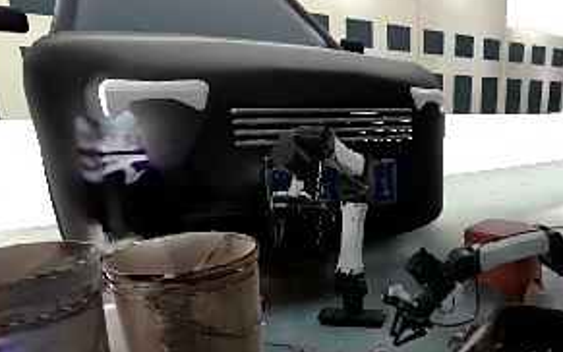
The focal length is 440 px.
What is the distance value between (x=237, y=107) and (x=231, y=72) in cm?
11.2

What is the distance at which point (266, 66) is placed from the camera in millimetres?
1496

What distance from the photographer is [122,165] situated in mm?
1471

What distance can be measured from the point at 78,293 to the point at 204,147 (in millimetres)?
603

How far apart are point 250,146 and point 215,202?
0.20m

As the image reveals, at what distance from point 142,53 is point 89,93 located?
0.634ft

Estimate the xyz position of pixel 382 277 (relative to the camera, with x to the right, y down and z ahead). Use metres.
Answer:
(0.374, 0.376, 1.579)

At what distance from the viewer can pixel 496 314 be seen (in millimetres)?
985

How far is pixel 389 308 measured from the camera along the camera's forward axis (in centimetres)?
131.5

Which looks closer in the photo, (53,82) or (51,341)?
(51,341)

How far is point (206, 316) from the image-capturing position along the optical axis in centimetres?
91.8

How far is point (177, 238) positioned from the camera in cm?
117.4

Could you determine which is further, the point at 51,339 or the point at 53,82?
the point at 53,82

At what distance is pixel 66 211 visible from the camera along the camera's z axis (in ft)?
5.50

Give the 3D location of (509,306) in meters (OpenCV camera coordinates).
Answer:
(0.594, 0.338, 1.019)

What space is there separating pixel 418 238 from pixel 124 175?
4.051 ft

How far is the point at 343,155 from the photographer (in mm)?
1124

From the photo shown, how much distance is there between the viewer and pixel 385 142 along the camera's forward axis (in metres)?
1.54

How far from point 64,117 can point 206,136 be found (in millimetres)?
415

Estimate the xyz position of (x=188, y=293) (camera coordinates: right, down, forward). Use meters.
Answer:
(-0.162, 0.228, 0.903)
